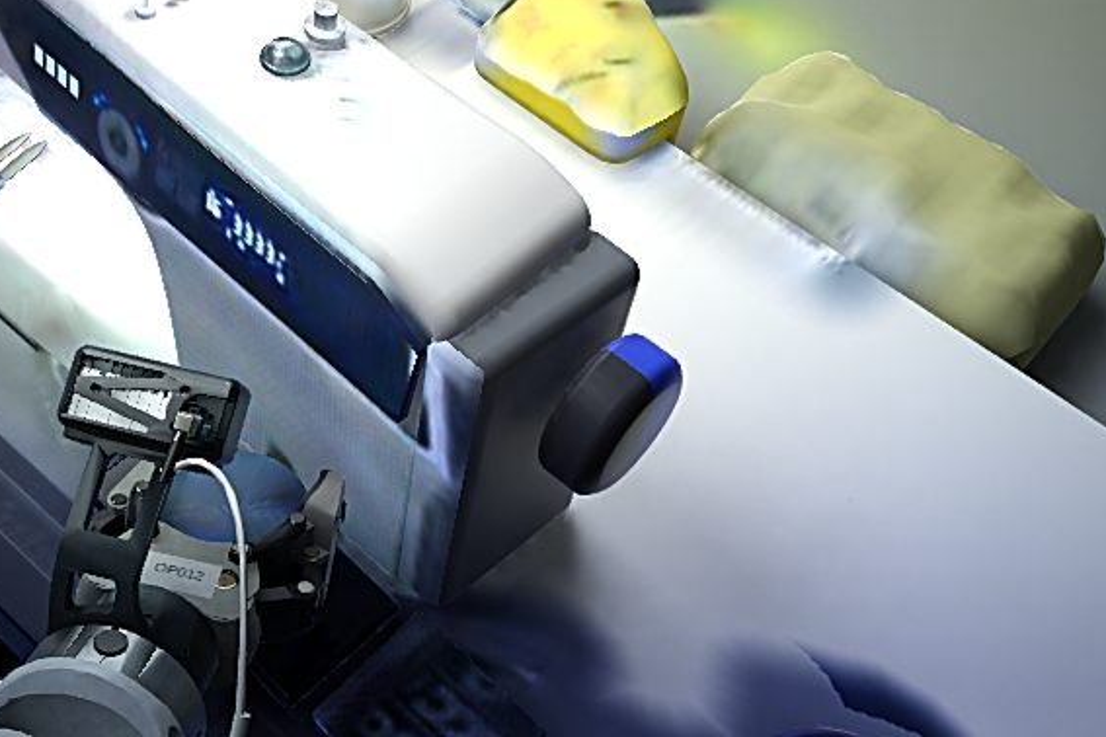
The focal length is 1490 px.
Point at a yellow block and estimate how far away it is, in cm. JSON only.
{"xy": [625, 96], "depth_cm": 95.6}
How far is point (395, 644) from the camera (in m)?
0.735
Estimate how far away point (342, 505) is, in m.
0.703
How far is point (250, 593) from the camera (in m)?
0.622
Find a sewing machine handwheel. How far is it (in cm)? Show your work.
Position in the image: (625, 410)
Endpoints: (560, 481), (660, 347)
Size in pixels = √((660 - 560)² + (481 - 347)²) = 167 px
Physical size ≈ 7.2 cm
Depth = focal length × physical size / size in pixels = 1490 × 7.2 / 167 = 64.2 cm
